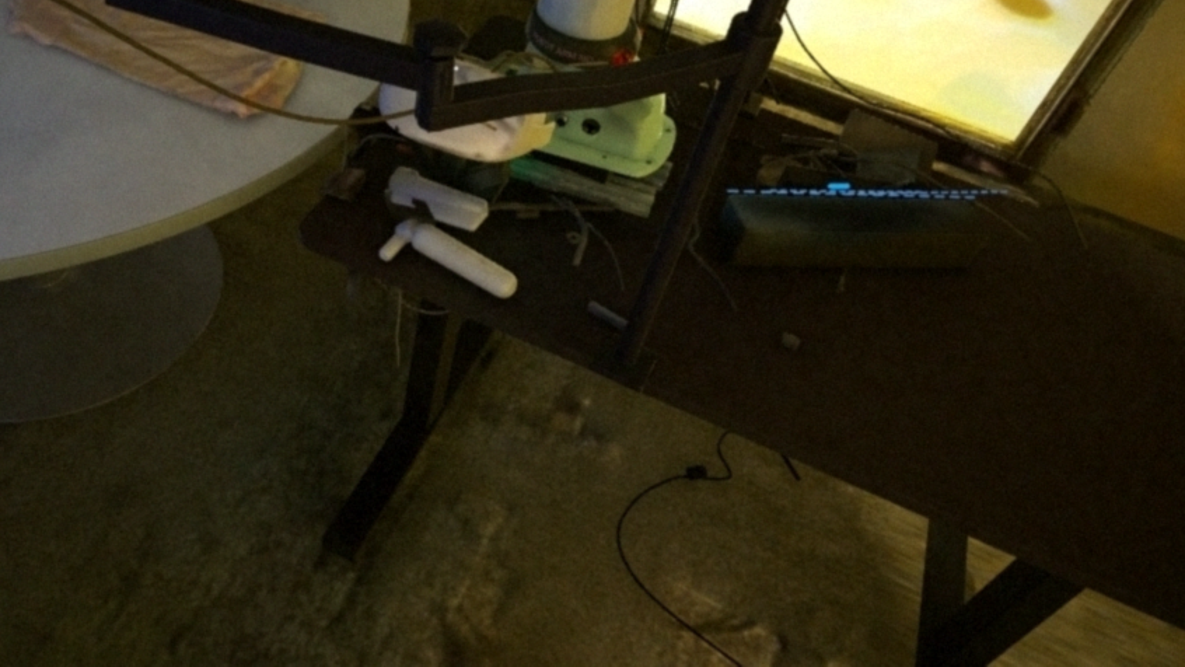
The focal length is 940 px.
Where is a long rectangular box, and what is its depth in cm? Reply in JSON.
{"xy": [932, 240], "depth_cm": 115.4}
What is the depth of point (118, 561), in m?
1.536
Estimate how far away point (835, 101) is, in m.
2.788
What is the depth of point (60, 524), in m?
1.566
